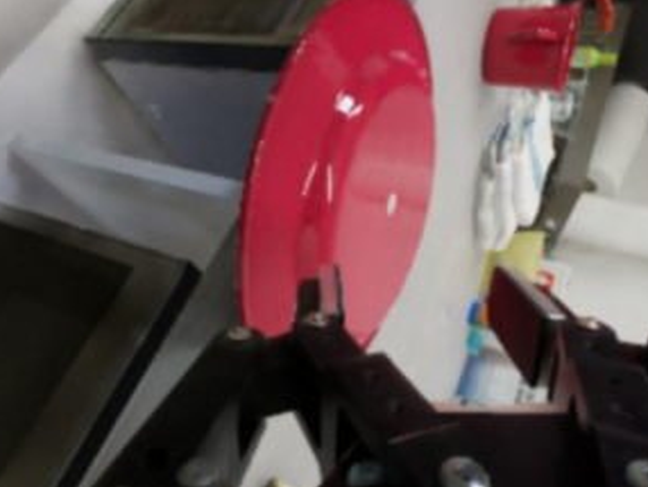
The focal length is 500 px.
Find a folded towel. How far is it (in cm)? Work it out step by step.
Position in the image: (497, 139)
Endpoints: (499, 251), (506, 113)
Size in pixels = sqrt((506 - 499)**2 + (251 - 113)**2) = 138 px
Actual size ~ 19.0 cm
Distance from the camera = focal length * actual size / size in pixels = 500 * 19.0 / 138 = 68.8 cm
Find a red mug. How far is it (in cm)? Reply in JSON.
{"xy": [526, 37], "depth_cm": 47.4}
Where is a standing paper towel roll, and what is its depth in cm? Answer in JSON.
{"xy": [597, 227], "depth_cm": 94.7}
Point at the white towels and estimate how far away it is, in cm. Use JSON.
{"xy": [526, 195], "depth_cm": 66.9}
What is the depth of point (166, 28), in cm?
50.4
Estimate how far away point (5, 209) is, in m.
0.449
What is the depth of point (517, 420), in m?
0.091
